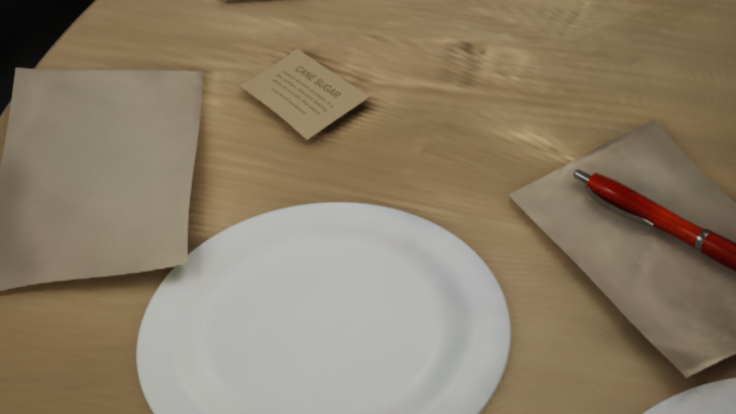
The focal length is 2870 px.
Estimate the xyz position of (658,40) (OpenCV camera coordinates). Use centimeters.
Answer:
(16.2, -9.3, 159.8)

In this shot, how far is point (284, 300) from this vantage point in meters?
1.47

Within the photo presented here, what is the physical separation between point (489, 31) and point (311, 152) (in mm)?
133

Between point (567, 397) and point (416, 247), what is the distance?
12.6cm

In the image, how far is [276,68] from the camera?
160.0 cm

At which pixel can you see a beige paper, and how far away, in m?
[86, 142], 1.572 m

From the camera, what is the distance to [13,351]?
4.834ft

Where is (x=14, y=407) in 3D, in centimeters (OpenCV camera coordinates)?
(-17.8, 10.1, 144.7)

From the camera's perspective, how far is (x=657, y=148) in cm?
153.7

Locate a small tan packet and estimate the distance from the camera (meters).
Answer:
(307,107), 1.575 meters

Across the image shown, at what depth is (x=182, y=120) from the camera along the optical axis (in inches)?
62.12

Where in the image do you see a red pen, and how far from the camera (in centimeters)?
[657,212], 148.6 centimeters

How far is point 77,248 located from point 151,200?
50mm

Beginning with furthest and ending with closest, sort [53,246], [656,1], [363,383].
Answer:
[656,1] → [53,246] → [363,383]

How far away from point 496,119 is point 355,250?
0.13m

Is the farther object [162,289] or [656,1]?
[656,1]

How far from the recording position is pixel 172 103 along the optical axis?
5.209 feet

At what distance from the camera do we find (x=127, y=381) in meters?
1.45

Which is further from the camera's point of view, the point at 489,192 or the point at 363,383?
the point at 489,192

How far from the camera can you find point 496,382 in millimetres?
1432
